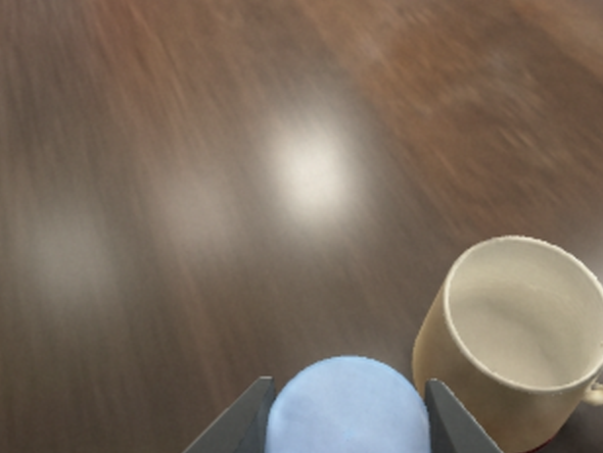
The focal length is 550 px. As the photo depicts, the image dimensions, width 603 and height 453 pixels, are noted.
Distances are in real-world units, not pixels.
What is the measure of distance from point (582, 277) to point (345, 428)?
8.43 inches

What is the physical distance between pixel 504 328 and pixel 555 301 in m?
0.043

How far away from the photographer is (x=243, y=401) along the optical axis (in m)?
0.097

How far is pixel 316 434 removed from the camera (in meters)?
0.100

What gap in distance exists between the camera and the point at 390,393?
0.339 feet

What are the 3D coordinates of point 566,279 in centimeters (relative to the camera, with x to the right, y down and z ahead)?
(14.0, 2.8, 28.0)

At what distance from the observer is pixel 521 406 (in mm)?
244

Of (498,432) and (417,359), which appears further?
(417,359)

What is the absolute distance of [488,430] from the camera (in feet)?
0.893

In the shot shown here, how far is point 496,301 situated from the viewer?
0.339 metres

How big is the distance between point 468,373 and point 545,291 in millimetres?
88

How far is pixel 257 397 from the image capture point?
0.324 feet

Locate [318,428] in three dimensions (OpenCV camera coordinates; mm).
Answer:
(3, 36, 101)

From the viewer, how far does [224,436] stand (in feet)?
0.276

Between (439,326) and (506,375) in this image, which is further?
(506,375)

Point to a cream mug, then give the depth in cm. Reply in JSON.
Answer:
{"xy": [535, 369], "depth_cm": 32.0}

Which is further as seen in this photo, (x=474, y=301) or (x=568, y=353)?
(x=474, y=301)
